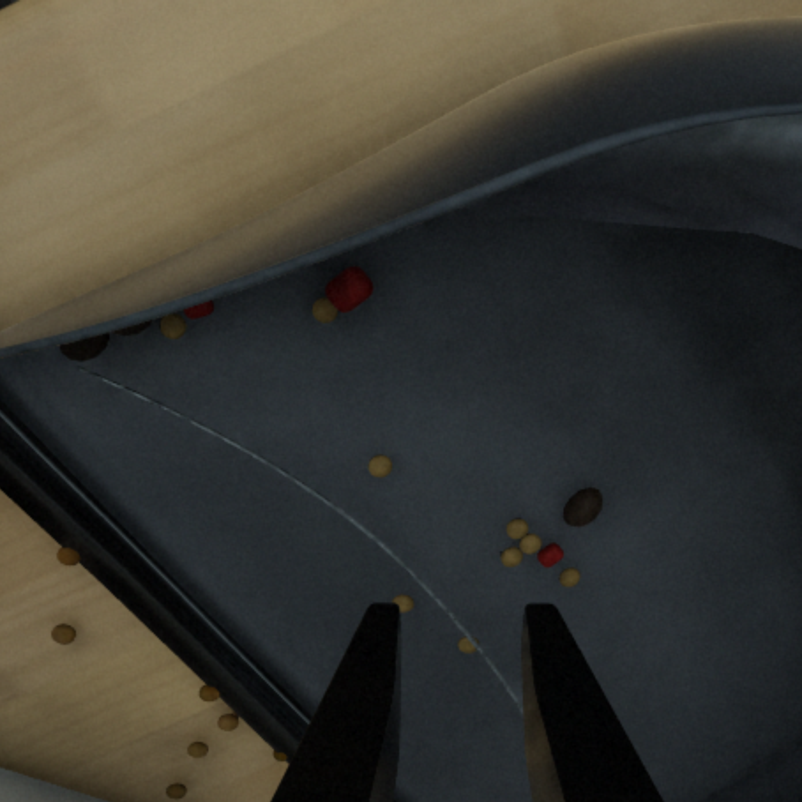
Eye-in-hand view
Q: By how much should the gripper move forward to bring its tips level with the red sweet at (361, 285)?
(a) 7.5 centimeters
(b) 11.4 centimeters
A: a
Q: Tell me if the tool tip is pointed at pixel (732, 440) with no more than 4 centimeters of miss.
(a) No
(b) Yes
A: a
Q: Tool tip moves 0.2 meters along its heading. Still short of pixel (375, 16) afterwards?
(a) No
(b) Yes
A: a
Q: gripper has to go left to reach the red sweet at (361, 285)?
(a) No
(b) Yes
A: b
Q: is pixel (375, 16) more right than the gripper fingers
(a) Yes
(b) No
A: b
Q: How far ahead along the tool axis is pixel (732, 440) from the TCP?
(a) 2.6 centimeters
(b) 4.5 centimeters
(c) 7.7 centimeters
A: c
